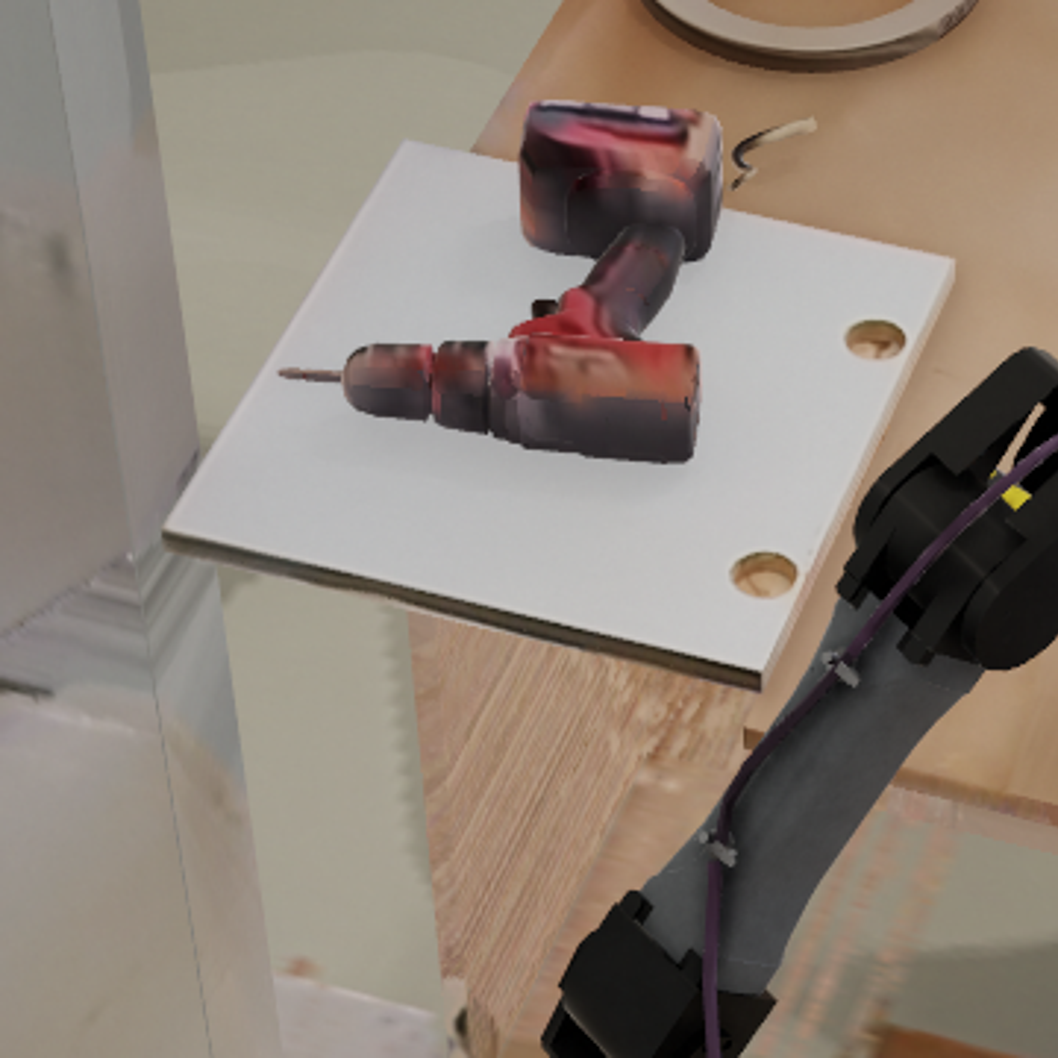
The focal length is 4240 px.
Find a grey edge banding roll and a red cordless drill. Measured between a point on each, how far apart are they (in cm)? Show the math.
Grey edge banding roll: at (930, 19), depth: about 269.3 cm
Red cordless drill: at (624, 166), depth: about 245.6 cm
Difference in the image plane: about 21.0 cm
Depth difference = 269.3 - 245.6 = 23.7 cm
Distance = sqrt(difference in the image plane^2 + depth difference^2) = sqrt(21.0^2 + 23.7^2) = 31.7 cm
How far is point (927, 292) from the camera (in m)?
2.505
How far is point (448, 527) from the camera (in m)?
2.355
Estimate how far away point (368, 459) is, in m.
2.392
